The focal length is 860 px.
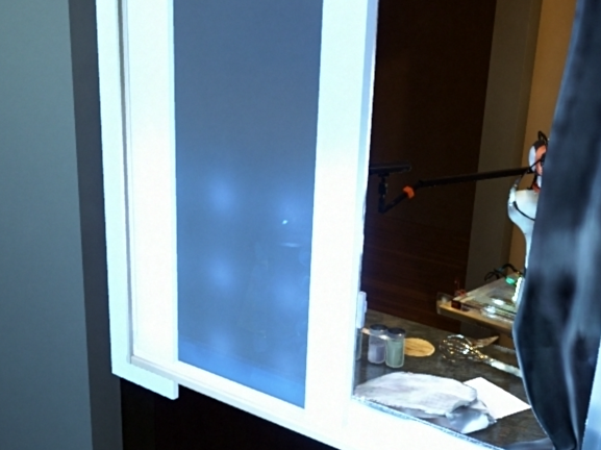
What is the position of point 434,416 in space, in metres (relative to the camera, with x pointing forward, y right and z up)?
(1.767, 0.281, -0.397)

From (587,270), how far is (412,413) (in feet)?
1.767

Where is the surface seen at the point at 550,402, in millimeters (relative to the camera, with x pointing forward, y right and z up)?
(1566, 460, -326)

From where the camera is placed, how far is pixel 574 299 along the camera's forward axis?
4.906 feet

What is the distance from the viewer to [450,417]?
1748 millimetres

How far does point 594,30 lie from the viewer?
1.331 metres

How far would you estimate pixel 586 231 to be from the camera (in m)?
1.439

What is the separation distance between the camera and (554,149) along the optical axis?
1412 millimetres

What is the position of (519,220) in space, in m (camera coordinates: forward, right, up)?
(2.639, 0.670, 0.012)

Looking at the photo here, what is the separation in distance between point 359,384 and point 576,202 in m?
0.692

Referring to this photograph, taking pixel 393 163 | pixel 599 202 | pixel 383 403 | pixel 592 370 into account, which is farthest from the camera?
pixel 393 163

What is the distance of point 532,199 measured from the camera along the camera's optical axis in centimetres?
261.2

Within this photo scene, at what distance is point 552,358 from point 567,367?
3.3 cm

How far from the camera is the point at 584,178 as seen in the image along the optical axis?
4.711 ft

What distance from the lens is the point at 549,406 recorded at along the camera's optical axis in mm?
1566

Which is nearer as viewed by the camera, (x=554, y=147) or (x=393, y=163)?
(x=554, y=147)

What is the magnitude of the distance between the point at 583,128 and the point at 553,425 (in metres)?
0.553

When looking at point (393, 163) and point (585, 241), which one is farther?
point (393, 163)

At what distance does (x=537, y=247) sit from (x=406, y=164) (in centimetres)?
128.6

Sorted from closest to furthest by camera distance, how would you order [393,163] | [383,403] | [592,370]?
[592,370], [383,403], [393,163]

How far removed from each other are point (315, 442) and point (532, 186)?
3.962 ft

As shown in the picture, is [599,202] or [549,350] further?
[549,350]

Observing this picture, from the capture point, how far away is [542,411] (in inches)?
61.44
